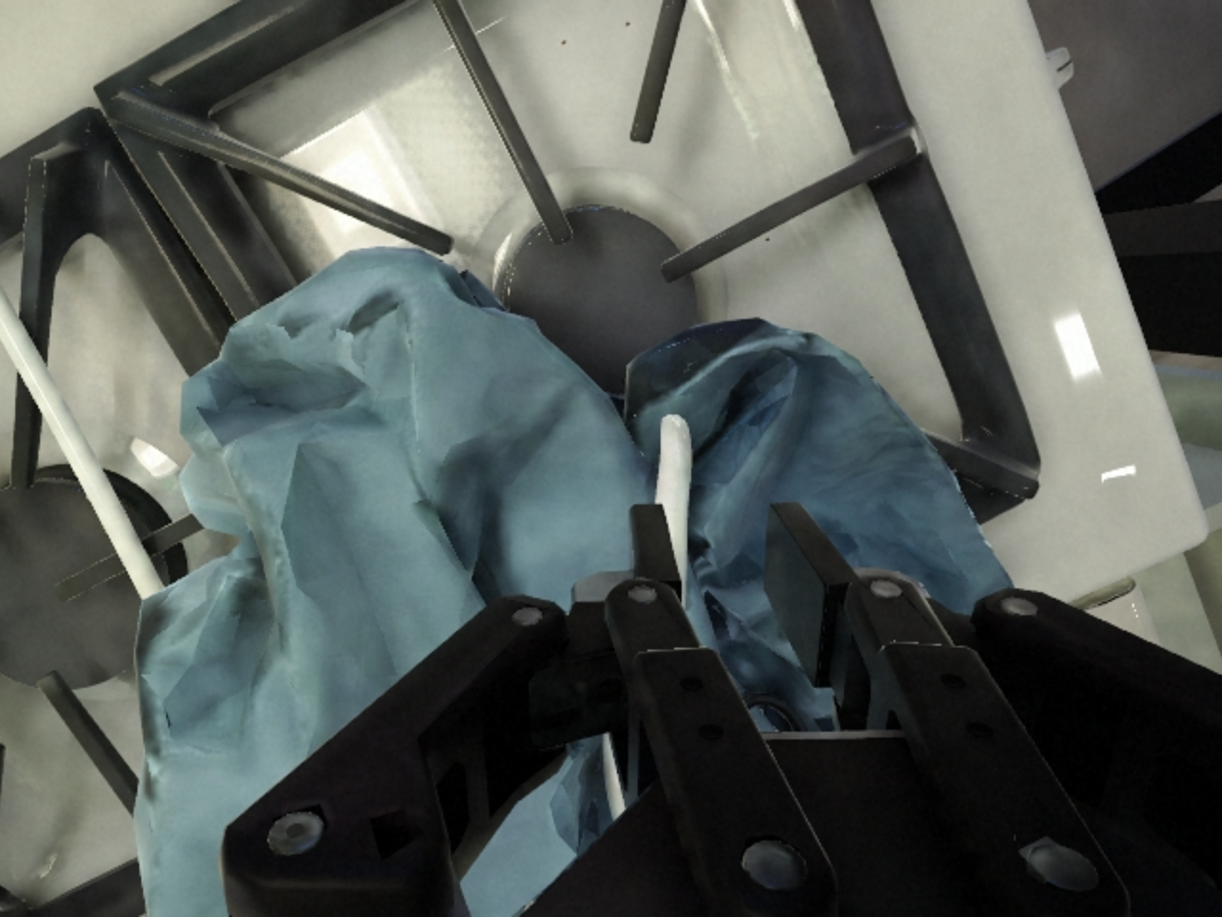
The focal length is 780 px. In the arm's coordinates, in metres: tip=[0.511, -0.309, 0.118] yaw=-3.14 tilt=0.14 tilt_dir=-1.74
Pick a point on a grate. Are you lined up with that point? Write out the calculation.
Grate: at (92, 176)
Going straight down, the gripper lands at: (679, 486)
Error right in the picture ≈ -0.181 m
Error up in the picture ≈ 0.091 m
Picture right, in the arm's axes = (cos(yaw), sin(yaw)) = (cos(-3.14), sin(-3.14)) = (-1.000, -0.002)
Picture up, in the arm's axes = (-sin(yaw), cos(yaw)) = (0.002, -1.000)
Move = error right · picture right + error up · picture up = -0.181 · (-1.000, -0.002) + 0.091 · (0.002, -1.000) = (0.181, -0.091) m
Target = tip + move = (0.511, -0.309) + (0.181, -0.091) = (0.692, -0.400) m
Length of the move = √(0.181² + (-0.091)²) = 0.203 m
Lined up (within 0.02 m)? 0.203 ≥ 0.02, so no
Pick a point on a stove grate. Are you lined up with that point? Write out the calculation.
Stove grate: at (863, 62)
Going straight down, the gripper lands at: (679, 486)
Error right in the picture ≈ 0.063 m
Error up in the picture ≈ 0.124 m
Picture right, in the arm's axes = (cos(yaw), sin(yaw)) = (cos(-3.14), sin(-3.14)) = (-1.000, -0.002)
Picture up, in the arm's axes = (-sin(yaw), cos(yaw)) = (0.002, -1.000)
Move = error right · picture right + error up · picture up = 0.063 · (-1.000, -0.002) + 0.124 · (0.002, -1.000) = (-0.063, -0.124) m
Target = tip + move = (0.511, -0.309) + (-0.063, -0.124) = (0.448, -0.433) m
Length of the move = √((-0.063)² + (-0.124)²) = 0.139 m
Lined up (within 0.02 m)? 0.139 ≥ 0.02, so no
